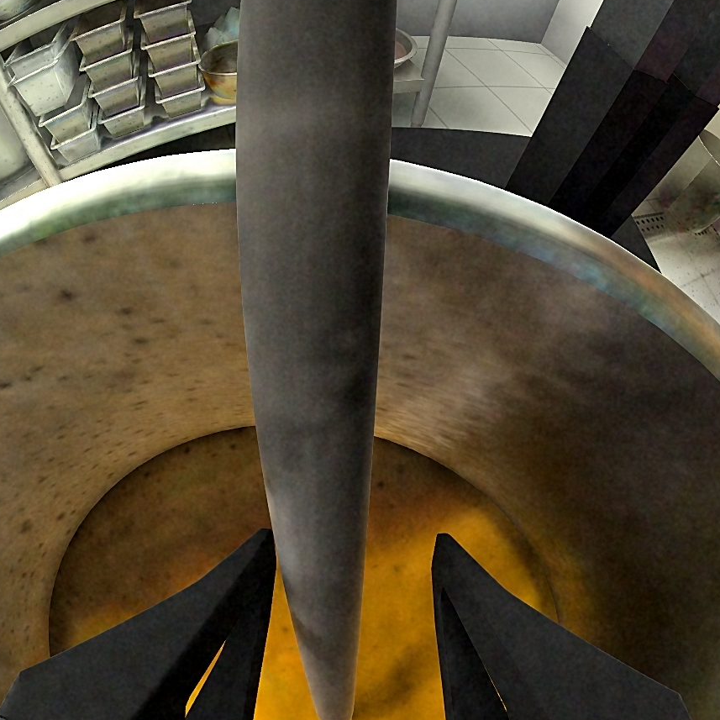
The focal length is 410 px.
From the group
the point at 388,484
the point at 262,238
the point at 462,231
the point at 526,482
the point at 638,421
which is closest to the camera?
the point at 262,238

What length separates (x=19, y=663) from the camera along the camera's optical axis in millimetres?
139

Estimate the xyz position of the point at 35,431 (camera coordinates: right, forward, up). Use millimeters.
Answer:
(-133, 129, -29)

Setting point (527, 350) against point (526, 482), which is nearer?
point (527, 350)

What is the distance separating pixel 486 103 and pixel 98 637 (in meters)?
1.469

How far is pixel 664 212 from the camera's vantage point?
1046 mm

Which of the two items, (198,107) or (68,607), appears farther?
(198,107)

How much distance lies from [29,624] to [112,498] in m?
0.112

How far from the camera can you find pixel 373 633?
8.20 inches

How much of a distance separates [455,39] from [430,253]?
6.088 feet

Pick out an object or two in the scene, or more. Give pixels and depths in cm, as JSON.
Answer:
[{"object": "long ladle", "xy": [324, 371], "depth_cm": 5.6}]

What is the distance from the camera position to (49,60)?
0.434m

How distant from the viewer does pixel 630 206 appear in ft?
1.334

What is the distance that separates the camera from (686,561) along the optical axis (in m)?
0.108

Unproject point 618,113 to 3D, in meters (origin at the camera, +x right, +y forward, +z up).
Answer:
(0.234, 0.272, 0.225)

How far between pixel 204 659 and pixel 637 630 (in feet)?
0.681

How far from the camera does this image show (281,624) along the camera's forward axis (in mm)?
205

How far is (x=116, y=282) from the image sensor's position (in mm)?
89
